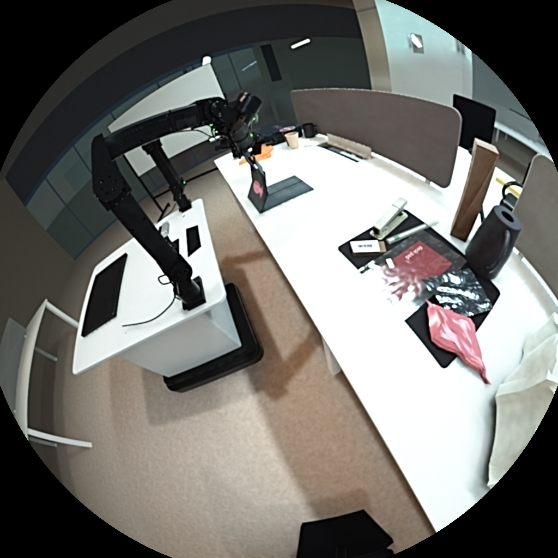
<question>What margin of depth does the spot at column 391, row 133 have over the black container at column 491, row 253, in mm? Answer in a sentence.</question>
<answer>The camera's distance to the spot at column 391, row 133 is greater than its distance to the black container at column 491, row 253 by 307 mm.</answer>
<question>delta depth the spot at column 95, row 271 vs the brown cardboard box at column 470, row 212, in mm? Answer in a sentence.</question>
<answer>Along the viewing axis, the spot at column 95, row 271 lies beyond the brown cardboard box at column 470, row 212 by 512 mm.</answer>
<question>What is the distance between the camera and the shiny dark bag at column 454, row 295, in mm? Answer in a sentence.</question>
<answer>The scene depth at the shiny dark bag at column 454, row 295 is 343 mm.</answer>
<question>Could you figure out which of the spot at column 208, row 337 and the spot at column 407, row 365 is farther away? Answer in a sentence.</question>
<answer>In this photo, of the spot at column 208, row 337 and the spot at column 407, row 365, the more distant one is the spot at column 208, row 337.</answer>
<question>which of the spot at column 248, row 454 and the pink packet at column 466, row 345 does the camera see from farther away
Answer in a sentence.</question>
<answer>Looking at the spot at column 248, row 454 and the pink packet at column 466, row 345, the one further back is the spot at column 248, row 454.</answer>
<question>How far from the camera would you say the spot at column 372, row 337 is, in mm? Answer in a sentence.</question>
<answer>In this image, the depth of the spot at column 372, row 337 is roughly 374 mm.</answer>
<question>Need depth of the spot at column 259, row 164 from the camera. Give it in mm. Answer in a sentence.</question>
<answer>The spot at column 259, row 164 has a depth from the camera of 600 mm.</answer>
